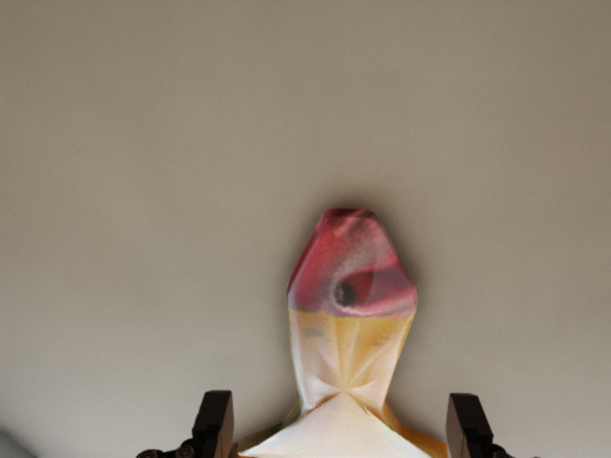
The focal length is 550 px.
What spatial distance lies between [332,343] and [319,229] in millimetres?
46

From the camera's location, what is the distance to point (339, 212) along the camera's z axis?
0.441 feet

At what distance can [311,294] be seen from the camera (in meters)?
0.154

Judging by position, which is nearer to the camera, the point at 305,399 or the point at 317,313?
the point at 317,313

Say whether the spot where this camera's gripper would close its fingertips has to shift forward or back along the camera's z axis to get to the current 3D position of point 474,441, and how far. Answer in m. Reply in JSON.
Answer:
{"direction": "back", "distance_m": 0.025}

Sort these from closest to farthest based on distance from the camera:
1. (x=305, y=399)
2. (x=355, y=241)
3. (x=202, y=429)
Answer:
1. (x=355, y=241)
2. (x=202, y=429)
3. (x=305, y=399)

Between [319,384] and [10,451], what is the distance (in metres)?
0.158

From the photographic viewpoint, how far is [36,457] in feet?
0.869

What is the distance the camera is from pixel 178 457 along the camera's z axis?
0.147m

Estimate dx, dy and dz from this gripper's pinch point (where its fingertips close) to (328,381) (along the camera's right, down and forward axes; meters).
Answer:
(-0.003, -0.007, 0.006)

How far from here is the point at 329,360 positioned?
17.5cm

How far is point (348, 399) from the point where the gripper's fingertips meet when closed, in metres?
0.014

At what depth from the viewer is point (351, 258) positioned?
0.461 ft

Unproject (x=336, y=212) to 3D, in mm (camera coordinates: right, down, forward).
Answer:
(8, -4, 134)

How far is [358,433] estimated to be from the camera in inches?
8.20

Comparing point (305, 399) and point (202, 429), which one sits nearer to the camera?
point (202, 429)

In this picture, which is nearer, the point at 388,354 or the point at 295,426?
the point at 388,354

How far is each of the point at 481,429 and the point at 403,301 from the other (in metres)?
0.043

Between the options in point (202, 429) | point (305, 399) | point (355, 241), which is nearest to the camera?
point (355, 241)

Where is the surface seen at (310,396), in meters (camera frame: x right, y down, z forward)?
(0.002, 0.059, 0.193)

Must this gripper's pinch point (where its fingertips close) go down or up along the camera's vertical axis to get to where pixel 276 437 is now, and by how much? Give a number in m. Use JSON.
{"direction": "down", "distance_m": 0.024}

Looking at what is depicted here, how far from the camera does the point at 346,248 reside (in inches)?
5.47

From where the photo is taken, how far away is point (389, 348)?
0.169 metres

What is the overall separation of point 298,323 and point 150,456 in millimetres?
54

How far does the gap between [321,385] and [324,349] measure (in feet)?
0.073

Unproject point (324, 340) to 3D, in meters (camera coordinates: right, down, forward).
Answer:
(0.006, 0.034, 0.168)
